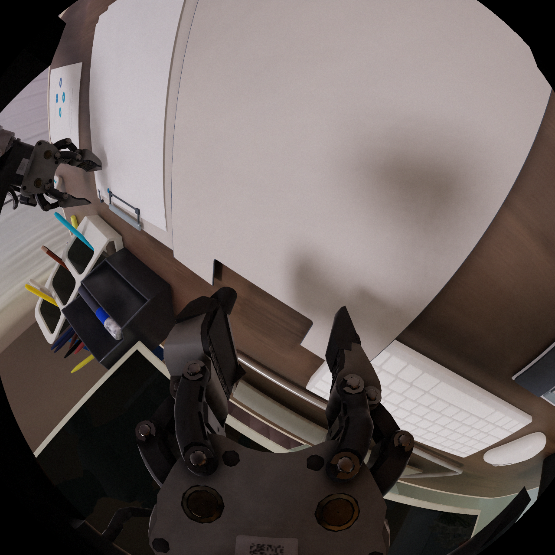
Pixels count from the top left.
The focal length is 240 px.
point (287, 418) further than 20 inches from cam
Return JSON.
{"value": false}
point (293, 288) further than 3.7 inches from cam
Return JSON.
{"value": true}
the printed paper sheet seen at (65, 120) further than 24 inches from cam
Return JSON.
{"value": false}
